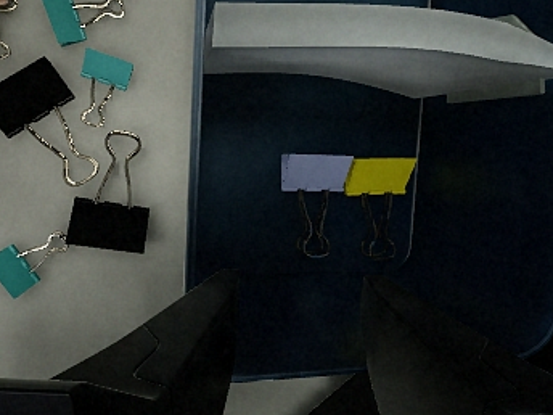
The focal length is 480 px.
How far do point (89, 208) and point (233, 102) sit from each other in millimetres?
83

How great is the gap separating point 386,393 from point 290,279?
0.151 meters

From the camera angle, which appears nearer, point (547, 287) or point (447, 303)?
point (547, 287)

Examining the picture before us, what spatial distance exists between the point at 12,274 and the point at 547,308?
0.705 feet

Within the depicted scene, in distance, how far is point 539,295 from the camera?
0.181 meters

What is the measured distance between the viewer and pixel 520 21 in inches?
7.38

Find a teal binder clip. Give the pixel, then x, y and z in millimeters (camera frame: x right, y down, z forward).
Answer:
[113,68], at (-72, -61, 210)

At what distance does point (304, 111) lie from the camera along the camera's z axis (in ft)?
0.789

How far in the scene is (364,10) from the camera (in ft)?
0.460

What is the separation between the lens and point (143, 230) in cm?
21.9

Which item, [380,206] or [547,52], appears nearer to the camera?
[547,52]

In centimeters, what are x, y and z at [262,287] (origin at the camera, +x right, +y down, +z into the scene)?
(-0.7, 3.7, 22.4)

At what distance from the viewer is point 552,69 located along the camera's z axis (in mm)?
164

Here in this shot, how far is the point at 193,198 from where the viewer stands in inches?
5.21

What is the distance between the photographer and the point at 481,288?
0.210m

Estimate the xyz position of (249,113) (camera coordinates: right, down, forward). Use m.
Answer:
(-0.013, -0.046, 0.233)

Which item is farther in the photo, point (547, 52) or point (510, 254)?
point (510, 254)

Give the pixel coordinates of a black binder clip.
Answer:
[126, 225]

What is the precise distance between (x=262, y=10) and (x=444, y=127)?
5.45 inches
